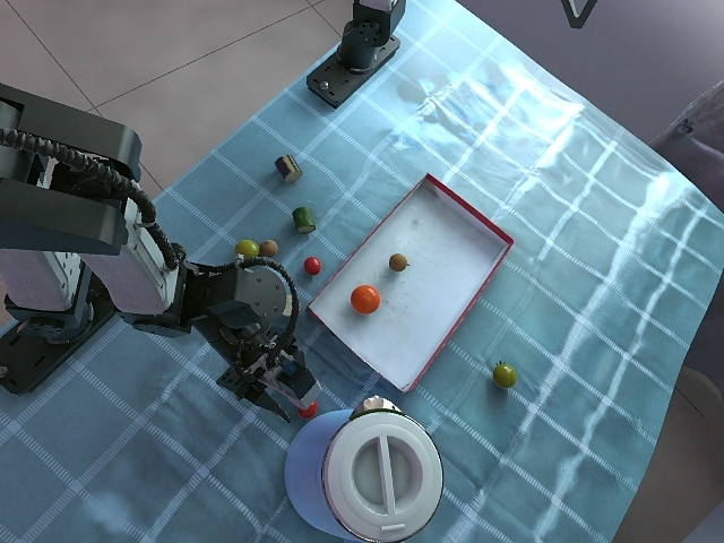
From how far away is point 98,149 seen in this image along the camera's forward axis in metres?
0.35

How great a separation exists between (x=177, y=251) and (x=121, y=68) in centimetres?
127.2

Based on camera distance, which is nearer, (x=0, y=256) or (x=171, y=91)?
(x=0, y=256)

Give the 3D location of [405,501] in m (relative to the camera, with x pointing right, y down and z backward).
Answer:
(0.041, 0.214, -0.484)

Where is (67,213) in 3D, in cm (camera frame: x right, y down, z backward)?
(-18.6, -3.7, -32.9)

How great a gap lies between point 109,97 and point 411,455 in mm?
1431

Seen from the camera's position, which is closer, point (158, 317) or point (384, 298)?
point (158, 317)

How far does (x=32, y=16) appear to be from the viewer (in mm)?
1542

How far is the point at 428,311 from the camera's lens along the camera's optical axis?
0.80 metres

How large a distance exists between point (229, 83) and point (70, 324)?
1219mm

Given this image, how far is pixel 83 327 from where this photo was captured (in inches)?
25.53

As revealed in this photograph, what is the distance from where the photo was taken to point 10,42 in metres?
1.50

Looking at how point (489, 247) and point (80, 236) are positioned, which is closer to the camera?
point (80, 236)

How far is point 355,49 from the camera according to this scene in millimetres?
855

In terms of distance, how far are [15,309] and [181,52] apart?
1317mm

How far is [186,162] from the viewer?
1471 millimetres

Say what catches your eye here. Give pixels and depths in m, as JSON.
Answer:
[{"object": "open box tray", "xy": [445, 222], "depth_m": 0.862}, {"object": "green tomato", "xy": [508, 378], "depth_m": 0.752}, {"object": "light blue pitcher", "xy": [348, 498], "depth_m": 0.466}, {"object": "orange tangerine", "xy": [362, 299], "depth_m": 0.742}]

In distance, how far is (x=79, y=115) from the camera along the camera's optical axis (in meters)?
0.35
